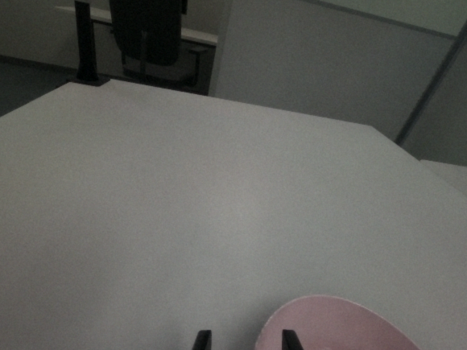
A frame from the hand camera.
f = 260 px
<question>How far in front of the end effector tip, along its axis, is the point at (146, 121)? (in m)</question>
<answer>0.313</answer>
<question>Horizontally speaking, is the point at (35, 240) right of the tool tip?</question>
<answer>no</answer>
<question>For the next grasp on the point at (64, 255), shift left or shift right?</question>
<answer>left</answer>
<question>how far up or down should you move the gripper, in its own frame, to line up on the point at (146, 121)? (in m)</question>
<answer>0.236 up</answer>
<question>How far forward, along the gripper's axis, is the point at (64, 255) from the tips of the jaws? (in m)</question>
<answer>0.079</answer>
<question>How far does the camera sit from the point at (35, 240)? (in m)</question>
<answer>0.222</answer>
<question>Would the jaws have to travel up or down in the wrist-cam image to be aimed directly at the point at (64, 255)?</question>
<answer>up</answer>
